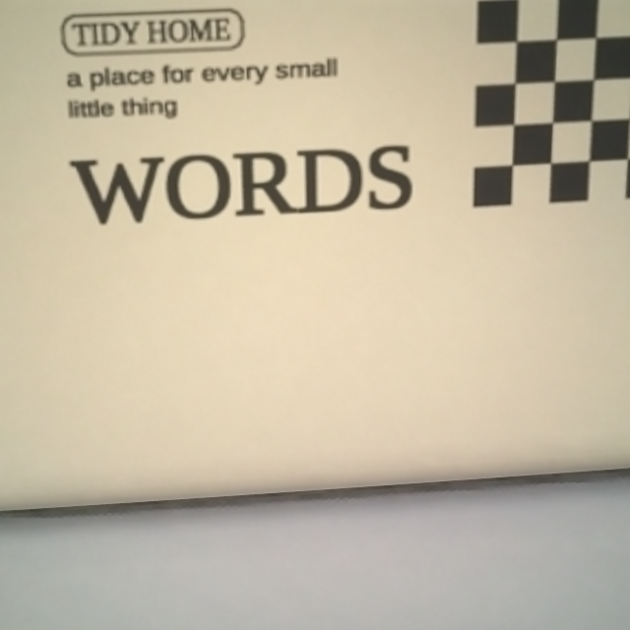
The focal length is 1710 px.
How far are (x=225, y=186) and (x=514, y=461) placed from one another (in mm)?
74

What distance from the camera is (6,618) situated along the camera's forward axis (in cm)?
27.6

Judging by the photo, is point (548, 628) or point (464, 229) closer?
point (548, 628)

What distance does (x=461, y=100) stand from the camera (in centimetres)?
28.1

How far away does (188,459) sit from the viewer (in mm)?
300

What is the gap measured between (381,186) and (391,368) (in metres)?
0.03

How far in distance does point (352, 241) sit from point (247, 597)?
0.06 m

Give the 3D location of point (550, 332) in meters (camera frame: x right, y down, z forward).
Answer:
(0.041, 0.003, 0.299)

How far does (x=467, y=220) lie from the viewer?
289mm

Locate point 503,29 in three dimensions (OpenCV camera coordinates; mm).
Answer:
(30, -46, 277)

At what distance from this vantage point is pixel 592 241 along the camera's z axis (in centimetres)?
29.4

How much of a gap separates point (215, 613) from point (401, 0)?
103mm

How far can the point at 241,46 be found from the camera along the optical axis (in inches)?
10.76

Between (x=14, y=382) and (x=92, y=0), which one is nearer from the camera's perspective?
(x=92, y=0)

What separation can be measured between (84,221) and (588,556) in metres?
0.10

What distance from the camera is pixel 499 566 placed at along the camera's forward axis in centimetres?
29.0

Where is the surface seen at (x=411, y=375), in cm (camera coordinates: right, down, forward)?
(1.7, 1.1, 29.9)

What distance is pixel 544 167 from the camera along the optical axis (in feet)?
0.94

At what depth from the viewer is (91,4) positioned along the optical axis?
0.27m

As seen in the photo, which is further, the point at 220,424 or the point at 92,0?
the point at 220,424

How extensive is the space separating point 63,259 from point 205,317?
26 millimetres
